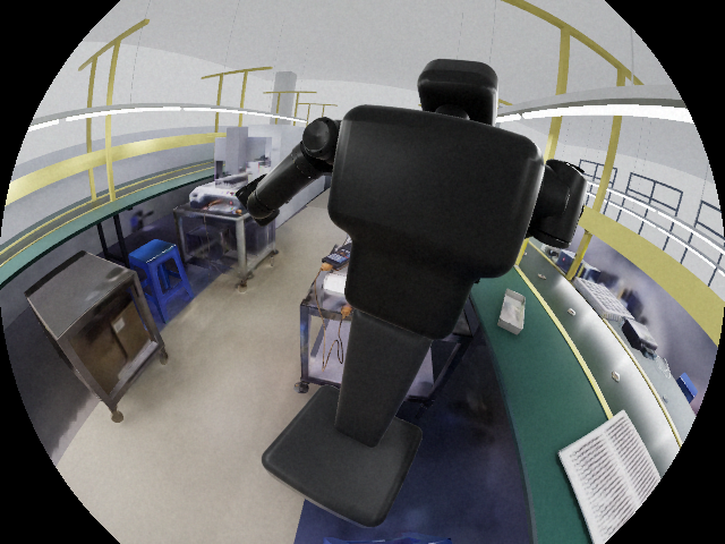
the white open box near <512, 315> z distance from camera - 0.723 m.
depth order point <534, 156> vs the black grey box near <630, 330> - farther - The black grey box near <630, 330>.
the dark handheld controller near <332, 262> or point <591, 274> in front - The dark handheld controller near <332, 262>.
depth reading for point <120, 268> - 0.806 m.
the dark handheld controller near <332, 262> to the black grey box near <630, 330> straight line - 1.382 m.
